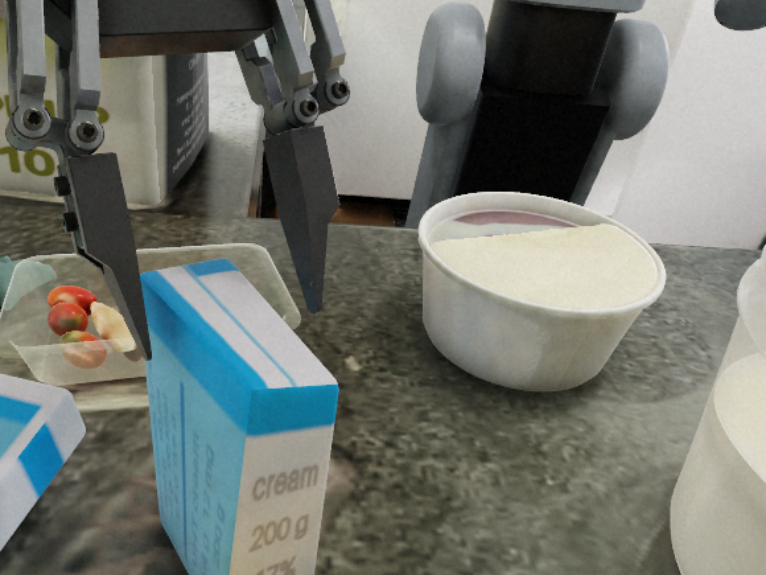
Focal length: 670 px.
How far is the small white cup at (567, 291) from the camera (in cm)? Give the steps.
Physical span ≈ 12.4 cm
Edge pixels: (422, 291), (661, 291)
Span in the image = 661 - 422 = 239 px
Depth = focal length · physical span / span in the image = 670 · 12.4 / 239 = 34.8 cm
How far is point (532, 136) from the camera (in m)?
0.80
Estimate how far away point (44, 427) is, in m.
0.25
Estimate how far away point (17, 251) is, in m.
0.45
